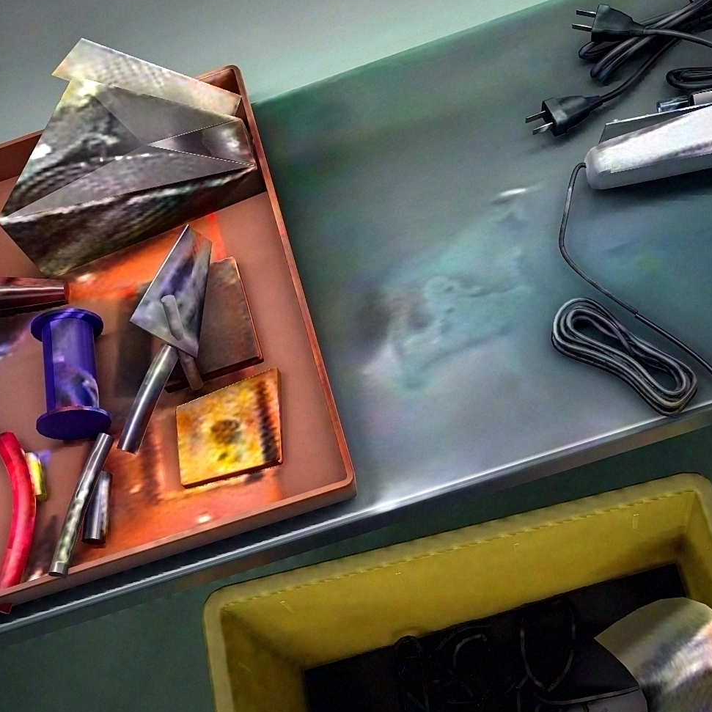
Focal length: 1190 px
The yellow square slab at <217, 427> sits 86.4 cm from the camera.
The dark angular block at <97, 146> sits 89.6 cm from the camera.
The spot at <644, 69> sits 92.8 cm from the camera.
